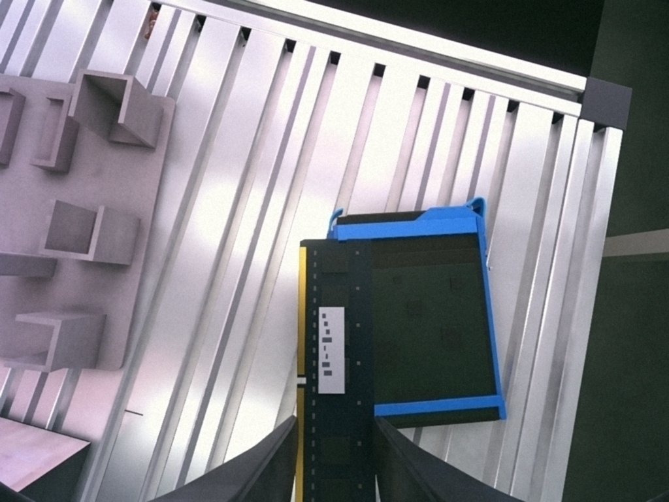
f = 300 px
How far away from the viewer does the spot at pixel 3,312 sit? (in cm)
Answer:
Estimated at 22.3 cm.
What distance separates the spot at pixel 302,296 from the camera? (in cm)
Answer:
That's 12.2 cm.
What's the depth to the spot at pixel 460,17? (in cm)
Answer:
Somewhere near 114.8 cm.
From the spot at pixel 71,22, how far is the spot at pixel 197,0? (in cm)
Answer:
About 10.6 cm.
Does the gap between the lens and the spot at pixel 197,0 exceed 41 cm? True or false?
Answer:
False
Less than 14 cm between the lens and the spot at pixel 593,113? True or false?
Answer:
False
